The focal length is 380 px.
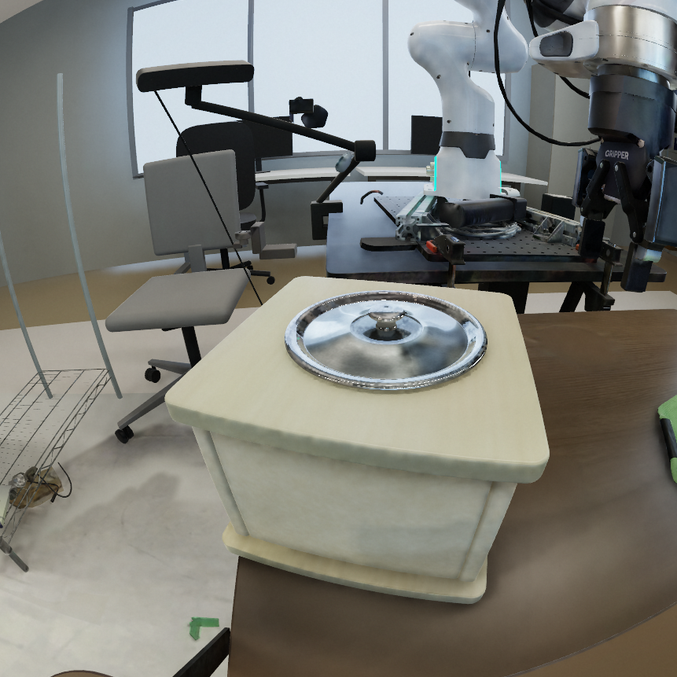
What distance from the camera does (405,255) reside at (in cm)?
53.6

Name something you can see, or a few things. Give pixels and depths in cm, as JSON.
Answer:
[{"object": "silver pot lid", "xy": [340, 326], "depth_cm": 18.8}, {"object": "black cylinder", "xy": [487, 215], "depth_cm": 57.9}, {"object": "wooden box", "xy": [353, 483], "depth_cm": 14.3}]

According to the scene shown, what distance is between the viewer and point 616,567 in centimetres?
15.1

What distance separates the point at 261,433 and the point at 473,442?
0.073 m

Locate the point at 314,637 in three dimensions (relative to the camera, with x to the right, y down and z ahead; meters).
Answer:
(-0.016, 0.146, 0.147)

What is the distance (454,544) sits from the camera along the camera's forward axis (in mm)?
146

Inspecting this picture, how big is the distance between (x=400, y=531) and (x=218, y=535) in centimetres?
98.4

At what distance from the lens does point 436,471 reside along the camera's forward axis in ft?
0.379

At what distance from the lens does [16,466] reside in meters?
1.098

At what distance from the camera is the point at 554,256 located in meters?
0.509

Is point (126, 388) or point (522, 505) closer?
point (522, 505)

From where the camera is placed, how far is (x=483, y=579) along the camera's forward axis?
159 mm

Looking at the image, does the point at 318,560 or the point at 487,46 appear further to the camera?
the point at 487,46

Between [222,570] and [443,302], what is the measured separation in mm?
957

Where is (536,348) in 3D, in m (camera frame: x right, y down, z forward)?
(0.214, 0.012, 0.374)

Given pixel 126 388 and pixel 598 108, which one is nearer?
pixel 598 108

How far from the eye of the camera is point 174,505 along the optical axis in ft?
3.371

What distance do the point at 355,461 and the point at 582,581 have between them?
0.161m
